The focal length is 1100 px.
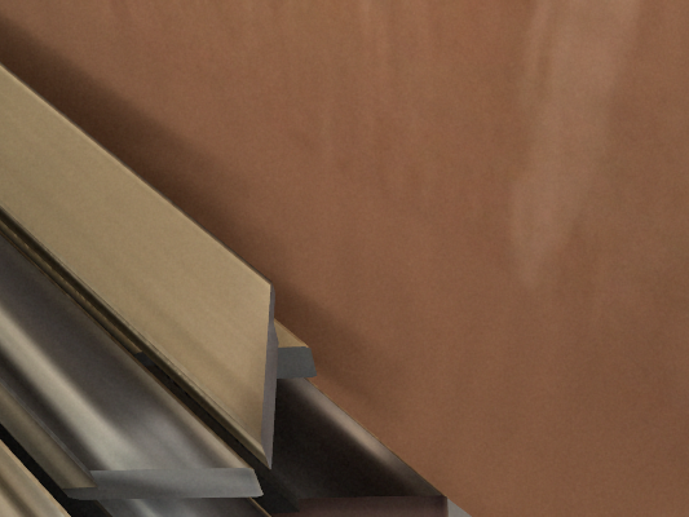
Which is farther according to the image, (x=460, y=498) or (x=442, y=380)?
(x=460, y=498)

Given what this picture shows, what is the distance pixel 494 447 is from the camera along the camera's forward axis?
0.253 meters

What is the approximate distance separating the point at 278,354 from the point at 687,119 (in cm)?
11.2

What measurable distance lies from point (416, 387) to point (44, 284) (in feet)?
0.290

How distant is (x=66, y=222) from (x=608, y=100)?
0.129 meters

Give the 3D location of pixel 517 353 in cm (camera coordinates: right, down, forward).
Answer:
(3.5, 1.9, 22.2)

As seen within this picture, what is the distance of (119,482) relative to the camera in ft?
0.699

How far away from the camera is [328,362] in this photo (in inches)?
11.28

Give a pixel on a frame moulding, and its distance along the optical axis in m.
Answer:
(190, 336), 0.224 m

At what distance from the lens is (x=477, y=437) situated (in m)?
0.255

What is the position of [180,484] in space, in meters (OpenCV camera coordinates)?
(-0.032, 0.044, 0.213)

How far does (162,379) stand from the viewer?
256 millimetres

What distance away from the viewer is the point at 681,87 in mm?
153

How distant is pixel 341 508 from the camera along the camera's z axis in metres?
0.235

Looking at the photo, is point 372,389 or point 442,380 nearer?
point 442,380

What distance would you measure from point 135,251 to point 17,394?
0.129 ft

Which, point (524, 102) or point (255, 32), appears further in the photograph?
point (255, 32)

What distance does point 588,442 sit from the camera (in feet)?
0.735
